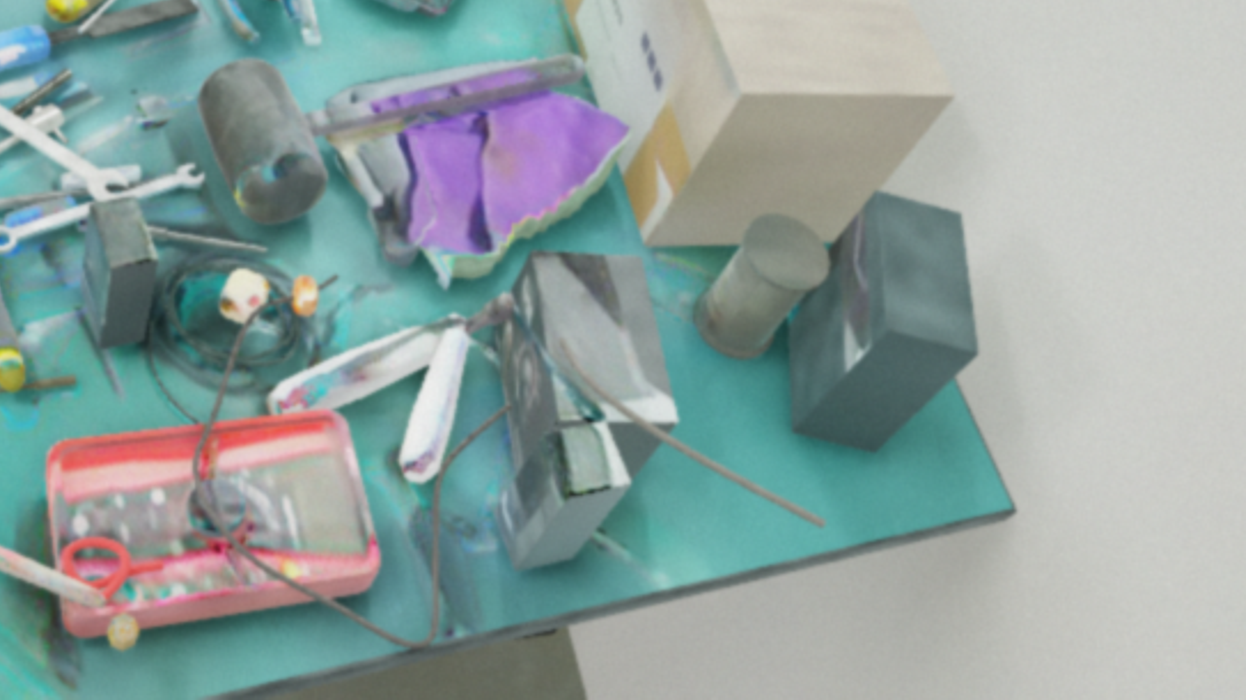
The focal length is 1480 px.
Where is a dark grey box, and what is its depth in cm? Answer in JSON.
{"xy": [870, 304], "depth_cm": 92.0}
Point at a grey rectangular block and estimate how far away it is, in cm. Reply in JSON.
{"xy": [561, 462], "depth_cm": 81.2}
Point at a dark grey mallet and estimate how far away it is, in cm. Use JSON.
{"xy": [242, 102], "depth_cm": 96.4}
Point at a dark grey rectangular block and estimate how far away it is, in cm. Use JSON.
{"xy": [111, 274], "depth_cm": 83.5}
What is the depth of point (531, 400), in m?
0.901
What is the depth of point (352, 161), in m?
1.011
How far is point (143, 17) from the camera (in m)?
1.059
